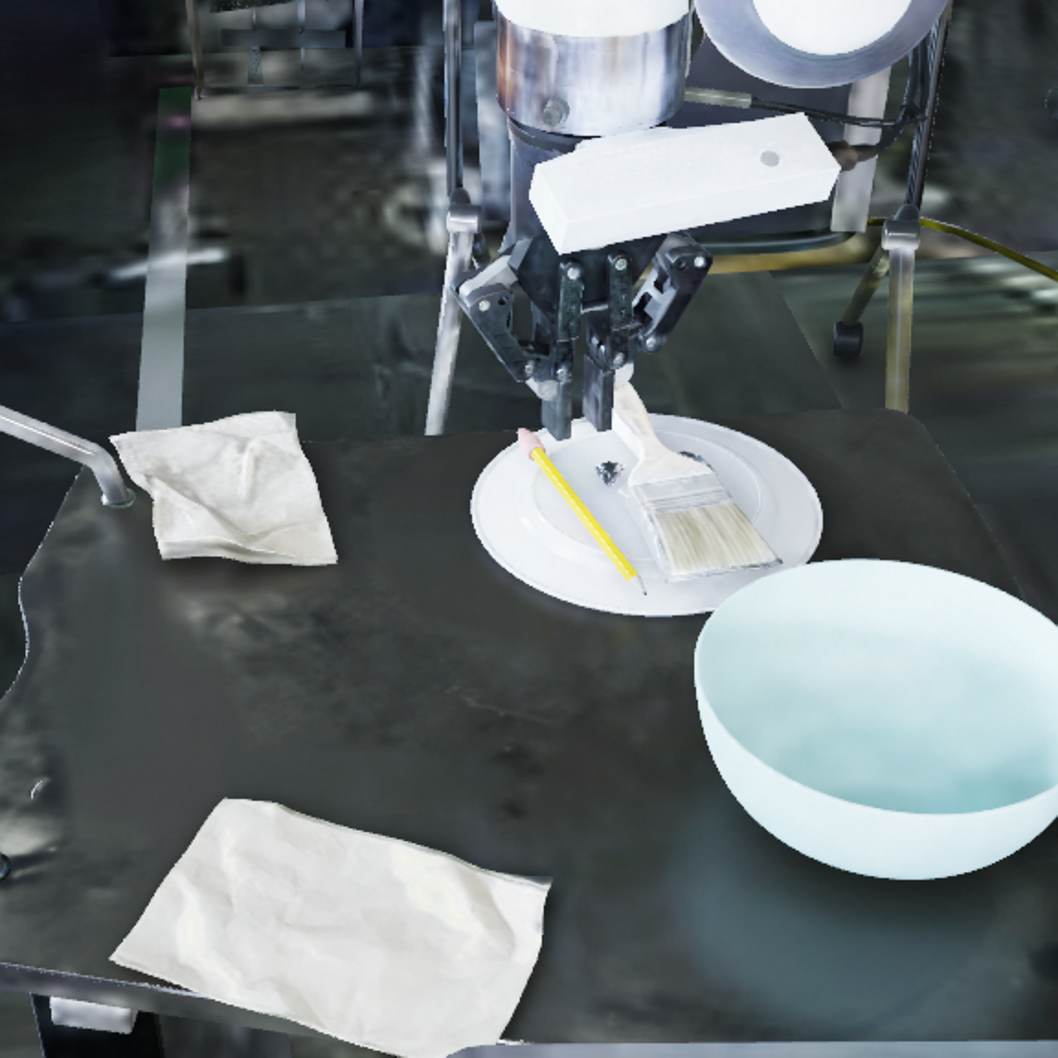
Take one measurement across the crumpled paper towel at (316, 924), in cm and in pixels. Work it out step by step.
Actual span ~ 16.4 cm
Endpoints: (163, 883), (526, 980)
Apparent span = sqrt((526 - 163)**2 + (980 - 883)**2) = 376 px
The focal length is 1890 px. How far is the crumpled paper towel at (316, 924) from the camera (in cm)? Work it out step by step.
Distance = focal length * actual span / apparent span = 1890 * 16.4 / 376 = 82.4 cm
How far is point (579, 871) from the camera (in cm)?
81.9
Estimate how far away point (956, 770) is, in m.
0.857
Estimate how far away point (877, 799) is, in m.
0.845
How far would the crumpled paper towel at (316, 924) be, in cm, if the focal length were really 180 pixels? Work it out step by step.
Distance = focal length * actual span / apparent span = 180 * 16.4 / 376 = 7.9 cm
